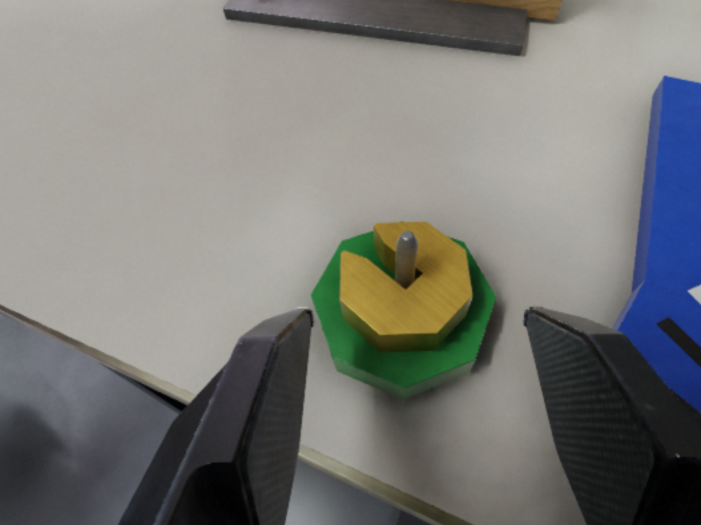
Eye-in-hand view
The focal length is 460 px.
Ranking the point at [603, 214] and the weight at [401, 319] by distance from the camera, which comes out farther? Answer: the point at [603, 214]
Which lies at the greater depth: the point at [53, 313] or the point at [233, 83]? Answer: the point at [233, 83]
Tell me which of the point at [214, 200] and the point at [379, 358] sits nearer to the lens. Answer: the point at [379, 358]
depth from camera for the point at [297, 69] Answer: about 21.8 centimeters
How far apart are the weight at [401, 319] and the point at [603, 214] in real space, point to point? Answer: about 9.7 centimeters
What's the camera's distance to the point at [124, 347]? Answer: about 14.9 centimeters
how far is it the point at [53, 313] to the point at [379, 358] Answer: about 11.0 centimeters
